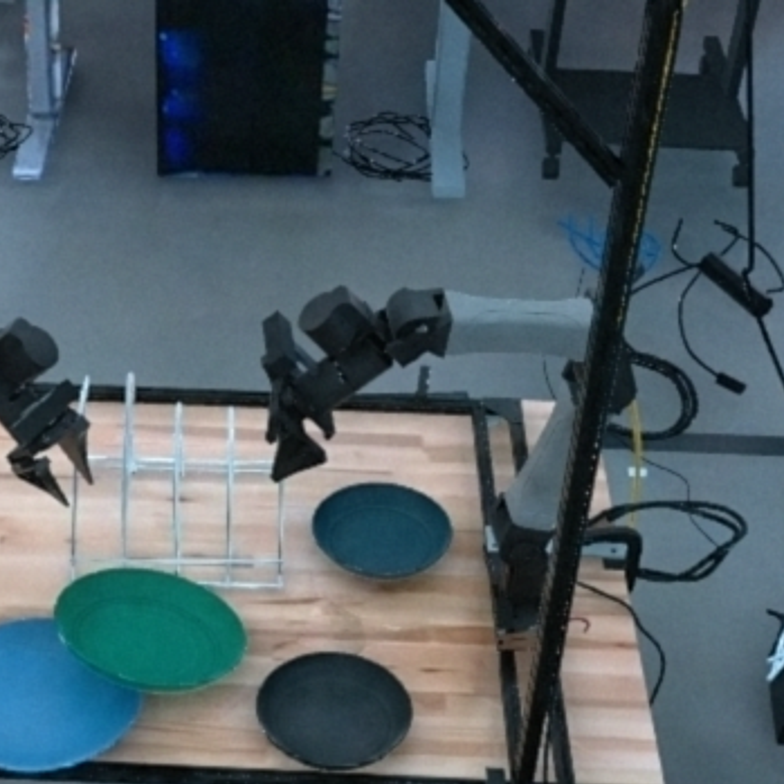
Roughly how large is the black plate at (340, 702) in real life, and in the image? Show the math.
Physical span ≈ 19.4 cm
Opposite edges: (256, 710), (412, 710)
Span in the image = 412 - 256 = 156 px
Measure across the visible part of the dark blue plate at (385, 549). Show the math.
Physical span ≈ 19.3 cm
Opposite edges: (312, 532), (453, 532)
Span in the image = 453 - 312 = 141 px
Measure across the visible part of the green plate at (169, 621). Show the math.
Physical span ≈ 24.3 cm
Opposite edges: (58, 631), (244, 631)
Span in the image = 244 - 58 = 186 px
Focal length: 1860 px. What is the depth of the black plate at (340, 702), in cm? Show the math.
Distance from the camera = focal length · physical span / span in the image = 1860 · 19.4 / 156 = 231.3 cm
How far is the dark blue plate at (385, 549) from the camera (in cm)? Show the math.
Distance from the camera = focal length · physical span / span in the image = 1860 · 19.3 / 141 = 254.6 cm
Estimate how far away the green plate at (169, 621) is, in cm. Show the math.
Distance from the camera = focal length · physical span / span in the image = 1860 · 24.3 / 186 = 243.0 cm
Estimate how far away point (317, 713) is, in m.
2.33
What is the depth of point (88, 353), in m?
4.29
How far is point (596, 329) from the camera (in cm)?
181.1
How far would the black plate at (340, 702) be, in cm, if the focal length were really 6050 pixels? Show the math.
Distance from the camera = focal length · physical span / span in the image = 6050 · 19.4 / 156 = 752.4 cm
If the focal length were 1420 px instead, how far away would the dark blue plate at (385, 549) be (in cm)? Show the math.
Distance from the camera = focal length · physical span / span in the image = 1420 · 19.3 / 141 = 194.4 cm
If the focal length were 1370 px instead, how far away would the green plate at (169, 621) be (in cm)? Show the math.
Distance from the camera = focal length · physical span / span in the image = 1370 · 24.3 / 186 = 179.0 cm
